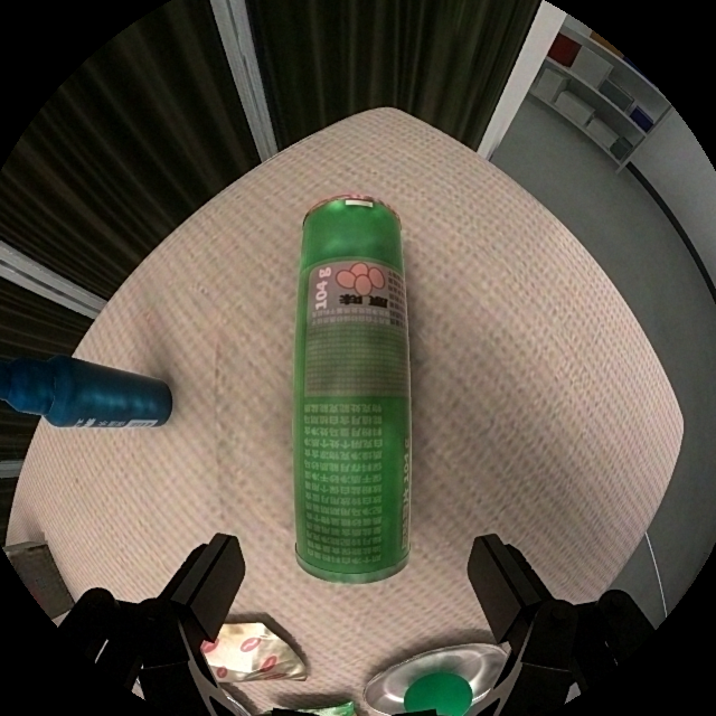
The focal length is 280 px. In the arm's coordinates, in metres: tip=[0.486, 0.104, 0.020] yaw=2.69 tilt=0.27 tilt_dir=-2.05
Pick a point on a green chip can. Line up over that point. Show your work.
Green chip can: at (338, 406)
Spot straight below the gripper: (356, 529)
Gap right in the image: about -0.007 m
Gap up in the image: about 0.056 m
Image right, in the arm's axes = (cos(yaw), sin(yaw)) = (cos(2.69), sin(2.69)) = (-0.900, 0.436)
Image up, in the arm's axes = (-sin(yaw), cos(yaw)) = (-0.436, -0.900)
Move = gap right * image right + gap up * image up = -0.007 * (-0.900, 0.436) + 0.056 * (-0.436, -0.900) = (-0.018, -0.053) m
New position = tip + move = (0.486, 0.104) + (-0.018, -0.053) = (0.468, 0.051) m
Length of the move = sqrt((-0.018)^2 + (-0.053)^2) = 0.056 m
Lined up before the move (within 0.02 m)? 0.056 >= 0.02, so no
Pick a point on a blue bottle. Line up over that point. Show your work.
Blue bottle: at (107, 399)
Spot straight below the gripper: (356, 529)
Gap right in the image: about -0.141 m
Gap up in the image: about 0.052 m
Image right, in the arm's axes = (cos(yaw), sin(yaw)) = (cos(2.69), sin(2.69)) = (-0.900, 0.436)
Image up, in the arm's axes = (-sin(yaw), cos(yaw)) = (-0.436, -0.900)
Move = gap right * image right + gap up * image up = -0.141 * (-0.900, 0.436) + 0.052 * (-0.436, -0.900) = (0.104, -0.108) m
New position = tip + move = (0.486, 0.104) + (0.104, -0.108) = (0.590, -0.004) m
Length of the move = sqrt(0.104^2 + (-0.108)^2) = 0.150 m
Lined up before the move (within 0.02 m)? 0.150 >= 0.02, so no
